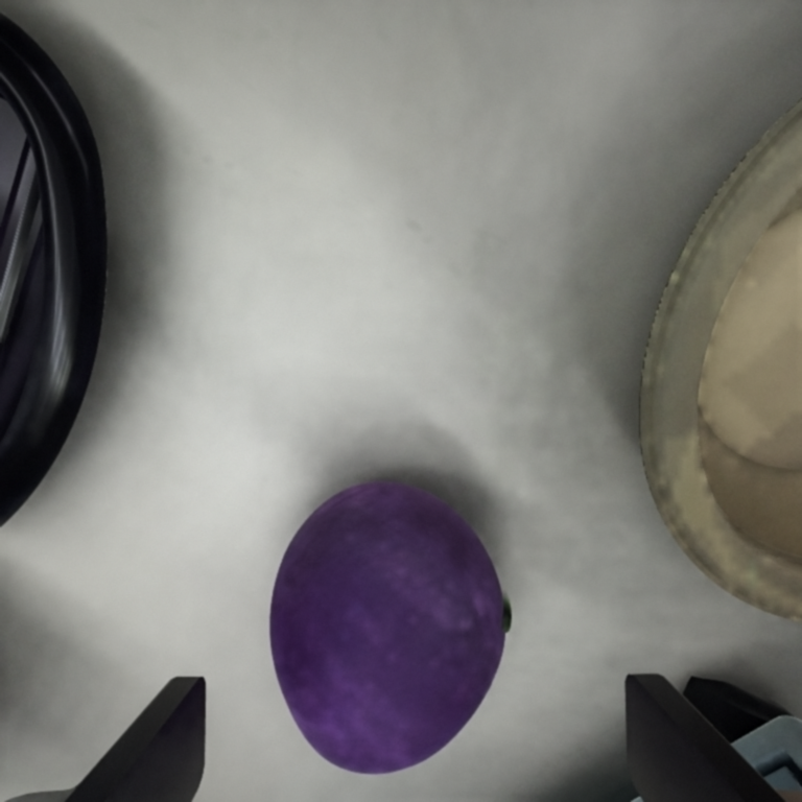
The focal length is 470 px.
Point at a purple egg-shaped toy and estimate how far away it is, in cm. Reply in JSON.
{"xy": [349, 665], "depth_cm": 10.9}
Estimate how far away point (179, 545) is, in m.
0.17
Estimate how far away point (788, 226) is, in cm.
13.8
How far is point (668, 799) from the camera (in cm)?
7.9
